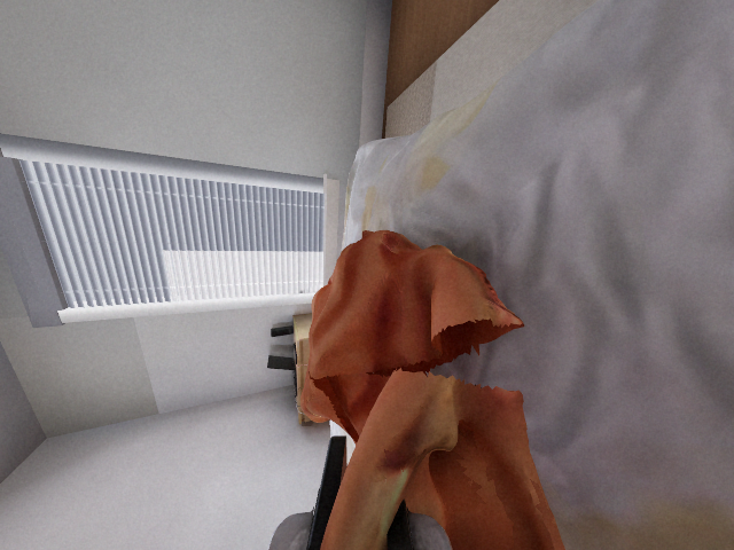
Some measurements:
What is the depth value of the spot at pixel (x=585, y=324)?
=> Its depth is about 14.0 cm.
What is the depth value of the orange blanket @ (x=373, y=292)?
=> Its depth is about 18.3 cm.
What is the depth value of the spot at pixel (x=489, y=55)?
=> Its depth is about 91.2 cm.
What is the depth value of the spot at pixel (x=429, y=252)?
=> Its depth is about 20.1 cm.
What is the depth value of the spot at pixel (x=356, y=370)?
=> Its depth is about 18.3 cm.
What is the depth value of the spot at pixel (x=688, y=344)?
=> Its depth is about 10.6 cm.
